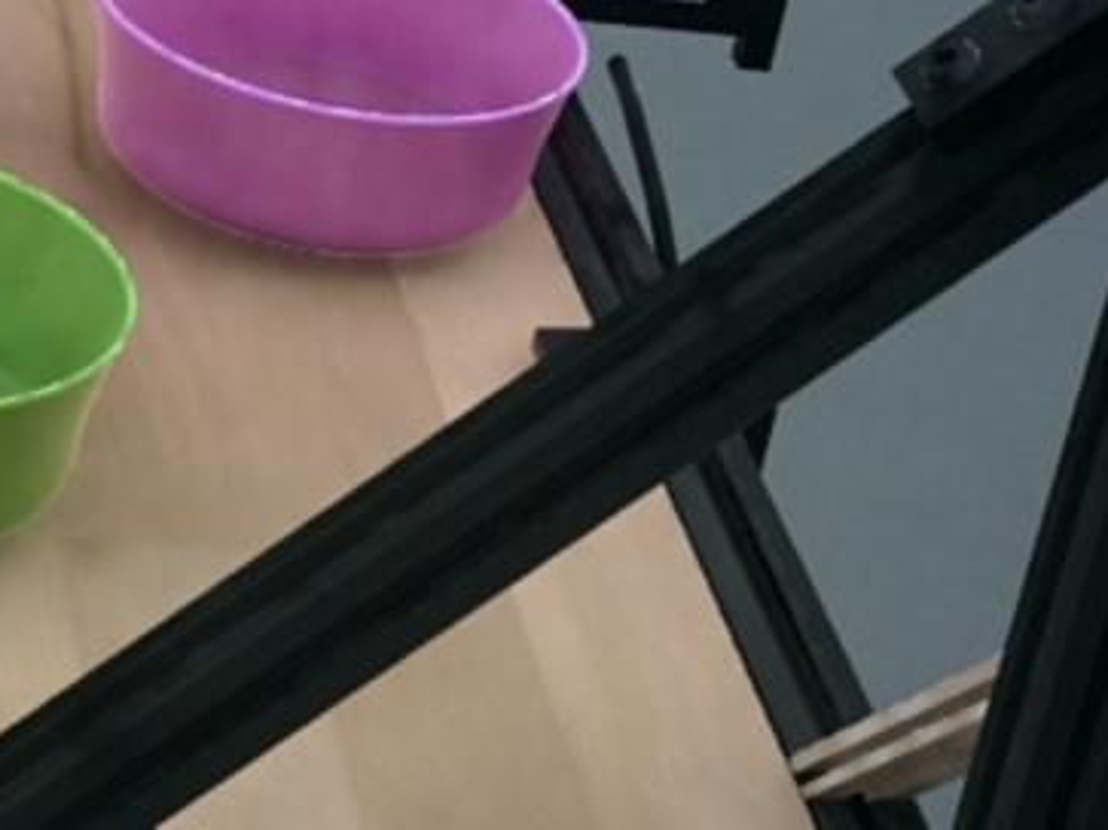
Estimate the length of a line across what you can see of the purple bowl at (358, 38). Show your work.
Actual span ≈ 10.6 cm
Edge pixels: (97, 24), (545, 136)
Apparent span = sqrt((545 - 97)^2 + (136 - 24)^2) = 462 px
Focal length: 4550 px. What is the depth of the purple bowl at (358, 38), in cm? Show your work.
Depth = focal length * actual span / apparent span = 4550 * 10.6 / 462 = 104.4 cm
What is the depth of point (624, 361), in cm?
68.3
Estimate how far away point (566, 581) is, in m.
0.937
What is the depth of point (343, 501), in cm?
70.2
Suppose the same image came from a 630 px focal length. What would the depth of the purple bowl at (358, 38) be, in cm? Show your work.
Depth = focal length * actual span / apparent span = 630 * 10.6 / 462 = 14.5 cm
